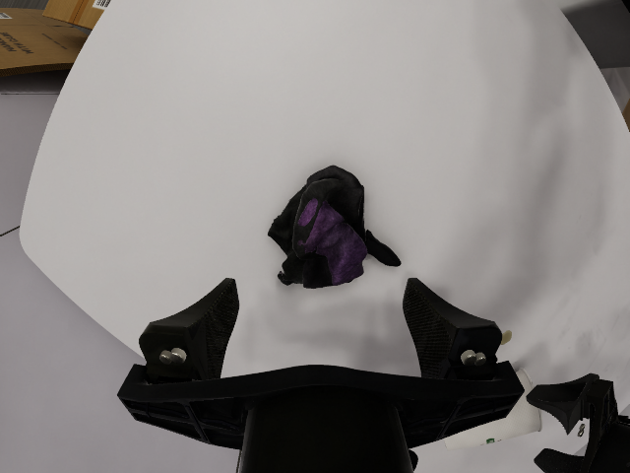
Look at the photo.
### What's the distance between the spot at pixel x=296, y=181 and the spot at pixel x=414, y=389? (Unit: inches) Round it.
7in.

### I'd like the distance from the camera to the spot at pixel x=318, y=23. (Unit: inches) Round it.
7in.

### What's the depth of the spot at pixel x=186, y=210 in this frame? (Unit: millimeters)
235mm.

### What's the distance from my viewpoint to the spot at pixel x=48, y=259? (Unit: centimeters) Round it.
25cm.

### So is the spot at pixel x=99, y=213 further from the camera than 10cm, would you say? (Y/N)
Y.

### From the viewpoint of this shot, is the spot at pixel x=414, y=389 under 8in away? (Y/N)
Y.

